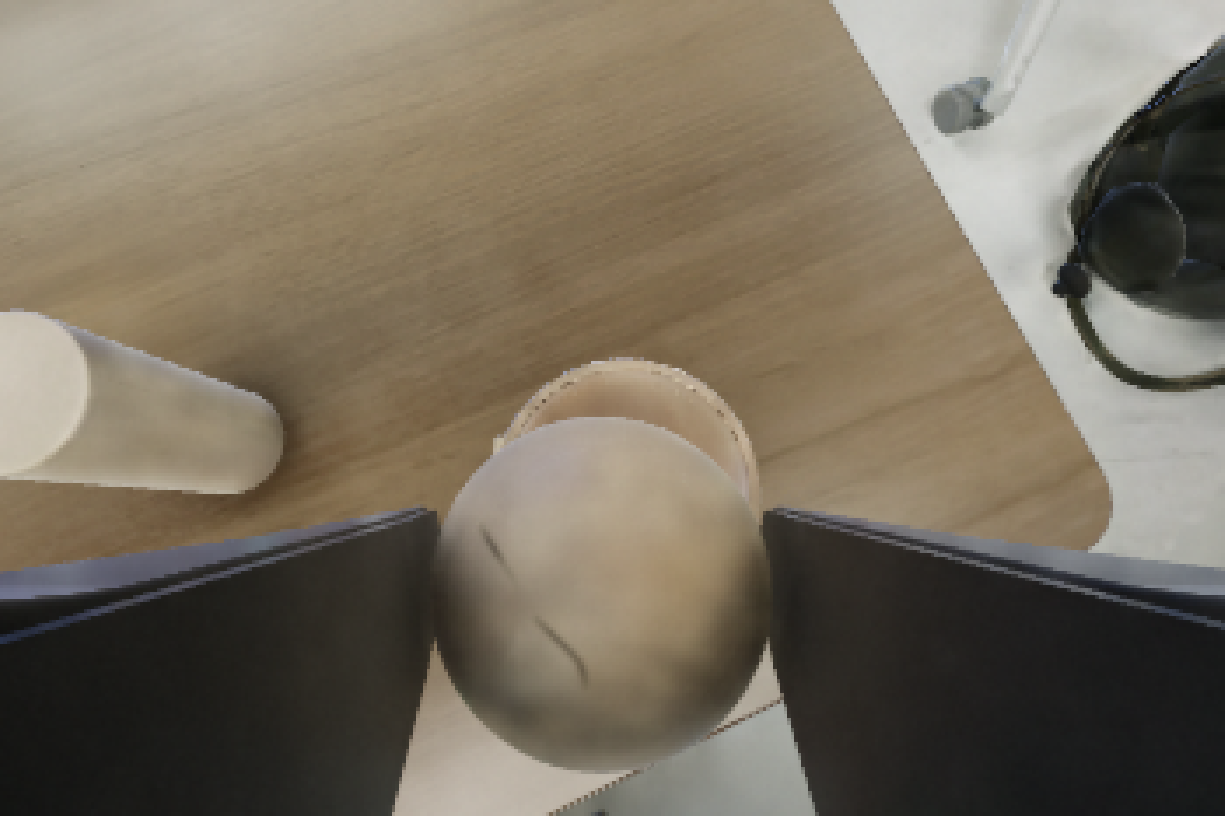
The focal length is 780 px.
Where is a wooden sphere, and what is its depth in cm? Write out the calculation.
Position in the image: (642, 656)
Endpoints: (602, 417), (602, 773)
Size in the image = 773 - 417 = 356 px
Actual size ≈ 3.8 cm
Depth = focal length · actual size / size in the image = 780 · 3.8 / 356 = 8.3 cm
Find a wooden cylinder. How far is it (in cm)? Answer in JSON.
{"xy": [75, 393], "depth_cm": 13.6}
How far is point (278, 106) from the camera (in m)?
0.244
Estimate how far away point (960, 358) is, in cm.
22.8
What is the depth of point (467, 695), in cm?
8.5
